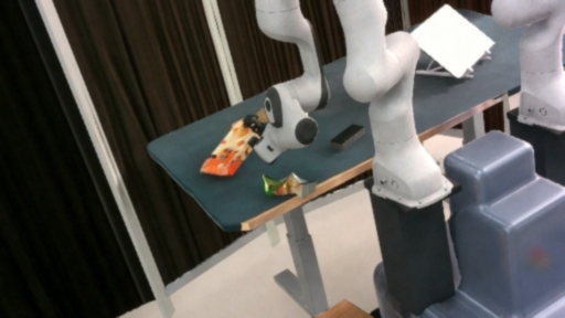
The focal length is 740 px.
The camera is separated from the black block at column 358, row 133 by 2.25m.
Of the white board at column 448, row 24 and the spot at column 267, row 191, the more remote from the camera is the white board at column 448, row 24.
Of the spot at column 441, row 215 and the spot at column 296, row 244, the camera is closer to the spot at column 441, row 215.
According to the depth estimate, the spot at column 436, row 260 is 2.06m from the camera.
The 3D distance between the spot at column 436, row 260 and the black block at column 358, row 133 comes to 0.45m.
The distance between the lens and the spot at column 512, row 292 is 1.96m.
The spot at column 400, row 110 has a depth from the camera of 1.84m.
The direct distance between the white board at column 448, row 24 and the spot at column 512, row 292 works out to 1.00m.
